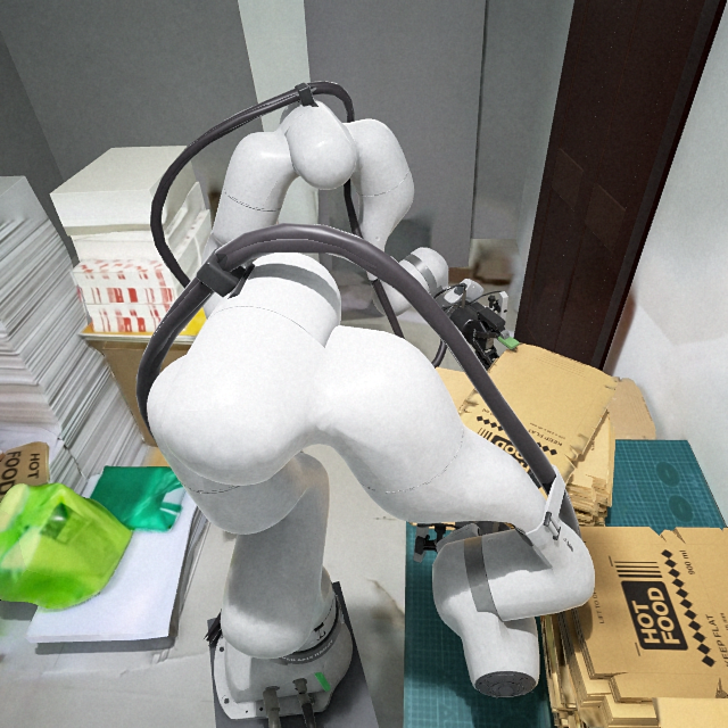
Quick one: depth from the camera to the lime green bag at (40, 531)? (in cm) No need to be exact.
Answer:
152cm
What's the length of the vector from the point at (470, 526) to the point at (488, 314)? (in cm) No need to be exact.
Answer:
55cm
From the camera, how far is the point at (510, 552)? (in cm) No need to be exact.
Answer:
62cm
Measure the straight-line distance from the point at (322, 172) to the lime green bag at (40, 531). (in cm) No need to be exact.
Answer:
127cm
